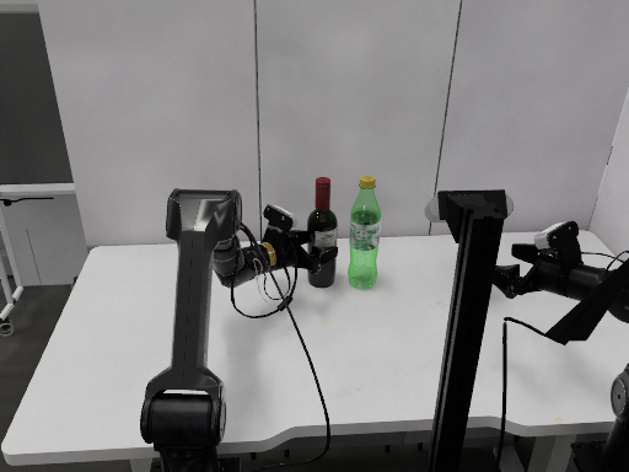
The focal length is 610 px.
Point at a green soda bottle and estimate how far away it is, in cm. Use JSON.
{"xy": [364, 213], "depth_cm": 119.3}
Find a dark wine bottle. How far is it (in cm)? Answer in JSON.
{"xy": [320, 236], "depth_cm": 122.0}
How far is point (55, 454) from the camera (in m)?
0.918
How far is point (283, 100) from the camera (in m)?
1.288
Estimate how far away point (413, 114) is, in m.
1.321
